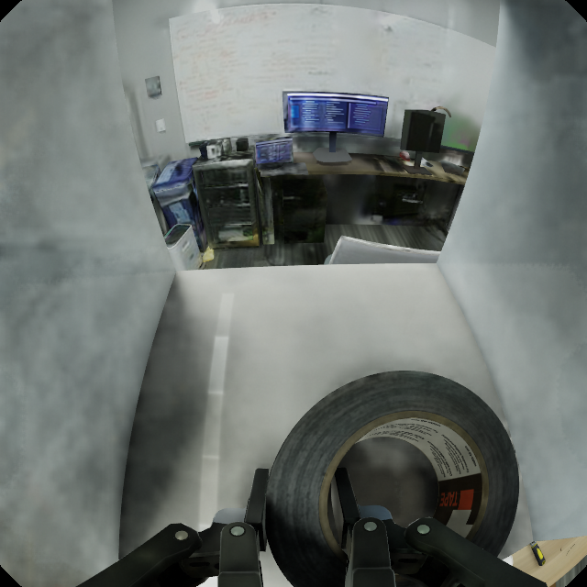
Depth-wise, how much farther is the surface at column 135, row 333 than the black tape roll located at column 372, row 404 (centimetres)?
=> 6.8 cm
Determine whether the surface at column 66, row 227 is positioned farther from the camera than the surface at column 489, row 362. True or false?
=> False
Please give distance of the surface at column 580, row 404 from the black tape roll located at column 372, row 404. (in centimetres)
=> 13.6 cm
